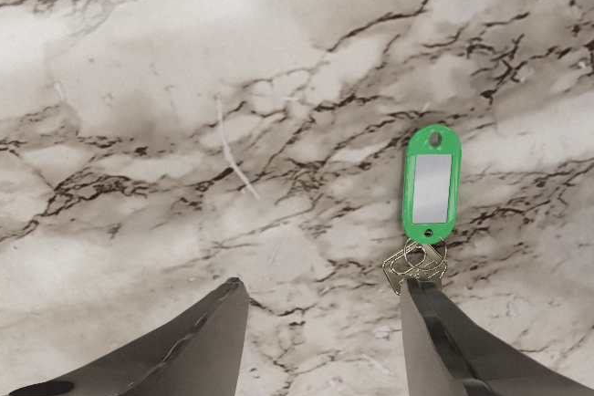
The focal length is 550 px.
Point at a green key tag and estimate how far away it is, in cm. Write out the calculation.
Pixel: (435, 178)
Edge pixels: (402, 206), (456, 216)
Span in the image = √((456 - 402)² + (216 - 206)²) = 55 px
Real span ≈ 2.3 cm
Depth = focal length · real span / span in the image = 550 · 2.3 / 55 = 23.0 cm
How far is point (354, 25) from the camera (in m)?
0.198
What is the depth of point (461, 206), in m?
0.226
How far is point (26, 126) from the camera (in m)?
0.204
